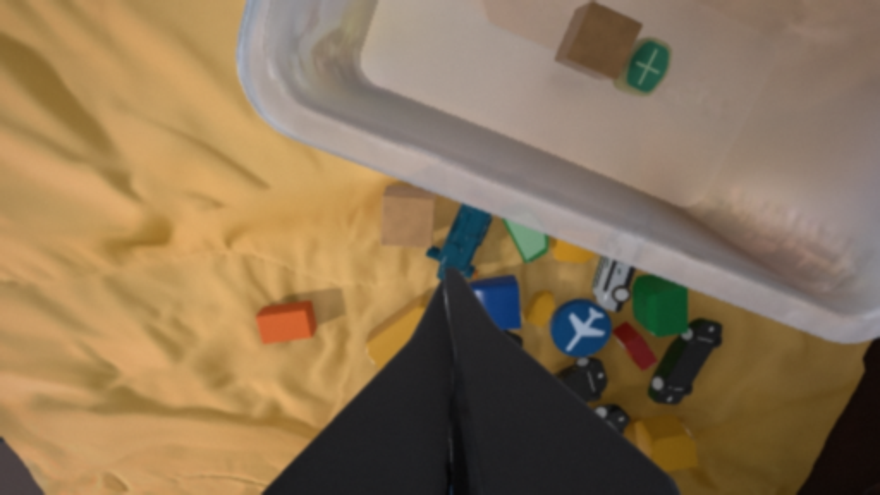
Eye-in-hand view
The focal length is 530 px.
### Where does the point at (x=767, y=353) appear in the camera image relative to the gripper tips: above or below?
The point at (x=767, y=353) appears below the gripper tips in the camera image.

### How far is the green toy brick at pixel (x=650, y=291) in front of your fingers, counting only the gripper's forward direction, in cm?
15.0 centimeters forward.

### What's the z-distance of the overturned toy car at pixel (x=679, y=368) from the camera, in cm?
I'd say 35.0 centimeters.

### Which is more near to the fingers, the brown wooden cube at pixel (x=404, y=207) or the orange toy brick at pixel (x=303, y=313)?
That's the brown wooden cube.

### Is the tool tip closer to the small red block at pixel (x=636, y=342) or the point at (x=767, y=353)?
The small red block at pixel (x=636, y=342) is nearest.

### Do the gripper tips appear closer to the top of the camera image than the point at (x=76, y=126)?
No.

